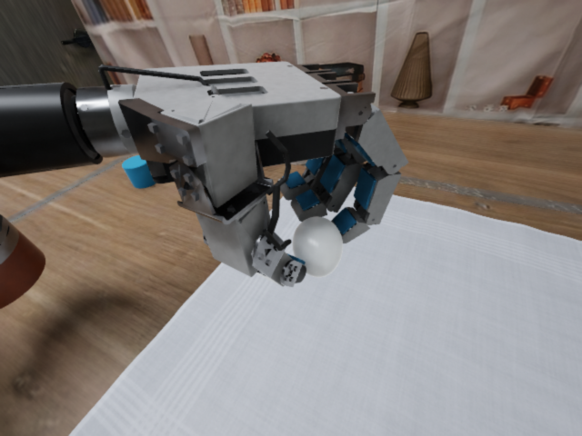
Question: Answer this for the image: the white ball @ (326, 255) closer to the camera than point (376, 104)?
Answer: yes

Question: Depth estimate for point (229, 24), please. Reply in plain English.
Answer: Estimated at 599 mm.

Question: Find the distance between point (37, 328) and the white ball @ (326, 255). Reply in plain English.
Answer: Around 289 mm, point to point.

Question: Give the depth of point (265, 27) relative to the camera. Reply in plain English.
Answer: Close to 573 mm.

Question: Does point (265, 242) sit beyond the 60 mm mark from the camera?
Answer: yes

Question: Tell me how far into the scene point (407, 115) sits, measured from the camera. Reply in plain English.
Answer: Close to 560 mm.

